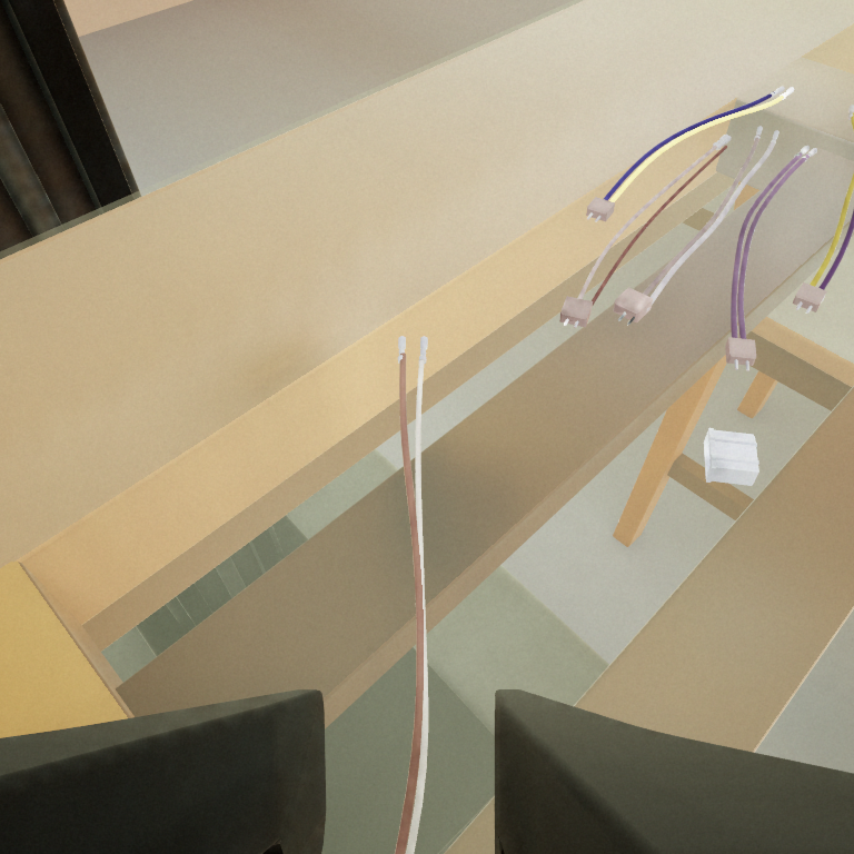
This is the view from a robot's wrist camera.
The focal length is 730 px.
[INFO] the spot at pixel 121,178 left-right offset from the jaws: 16.5 centimetres left
[INFO] axial distance tip to the spot at pixel 121,178: 29.4 centimetres
